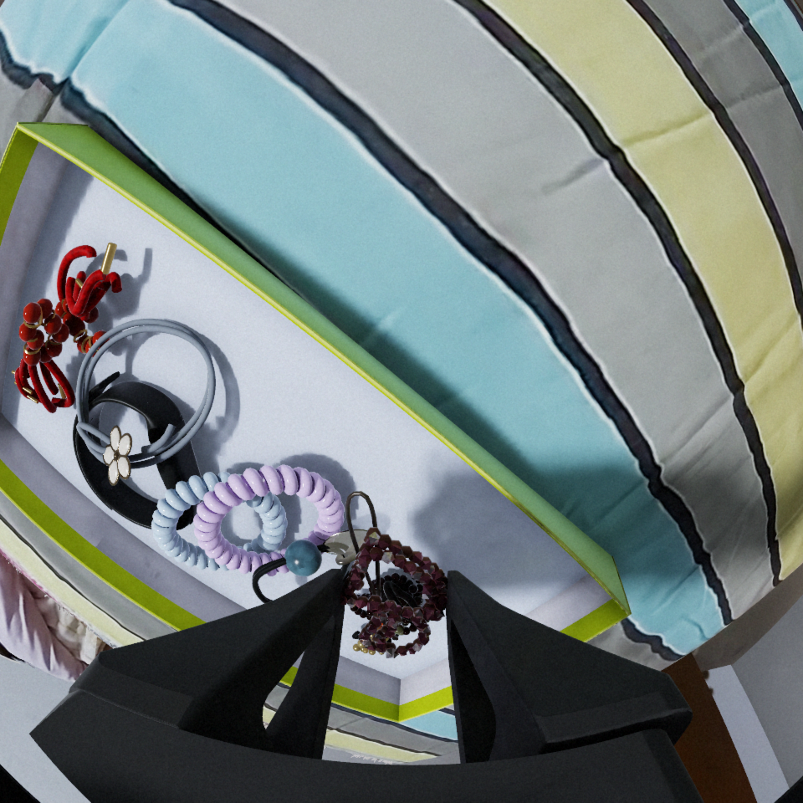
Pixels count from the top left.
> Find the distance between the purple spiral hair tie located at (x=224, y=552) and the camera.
125 mm.
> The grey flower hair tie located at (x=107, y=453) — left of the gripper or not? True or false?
True.
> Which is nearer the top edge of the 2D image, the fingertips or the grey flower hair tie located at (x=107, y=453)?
The grey flower hair tie located at (x=107, y=453).
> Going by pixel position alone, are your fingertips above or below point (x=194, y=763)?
Above.
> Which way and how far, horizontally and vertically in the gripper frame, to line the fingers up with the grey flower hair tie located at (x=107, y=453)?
95 mm left, 36 mm up.
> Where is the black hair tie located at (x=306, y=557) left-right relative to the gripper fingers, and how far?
31 mm left.
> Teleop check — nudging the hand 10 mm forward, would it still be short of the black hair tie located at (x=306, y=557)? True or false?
True.
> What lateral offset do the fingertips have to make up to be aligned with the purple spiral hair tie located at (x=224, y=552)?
62 mm left.
